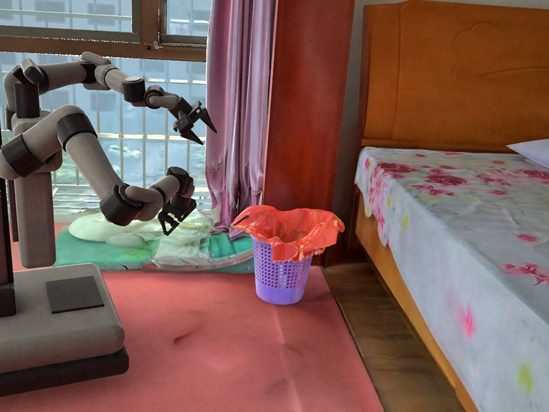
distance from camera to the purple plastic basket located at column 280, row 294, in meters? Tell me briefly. That's 2.24 m.
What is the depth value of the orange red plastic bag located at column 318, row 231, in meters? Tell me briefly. About 2.14 m from the camera.
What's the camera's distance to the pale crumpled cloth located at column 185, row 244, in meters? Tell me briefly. The depth is 2.52 m.
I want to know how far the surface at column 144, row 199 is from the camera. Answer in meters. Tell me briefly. About 1.41 m from the camera.
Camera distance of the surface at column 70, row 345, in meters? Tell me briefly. 1.60 m or so.
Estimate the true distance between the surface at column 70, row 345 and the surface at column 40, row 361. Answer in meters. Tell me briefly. About 0.08 m.
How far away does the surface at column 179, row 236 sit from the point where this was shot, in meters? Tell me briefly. Approximately 2.56 m.
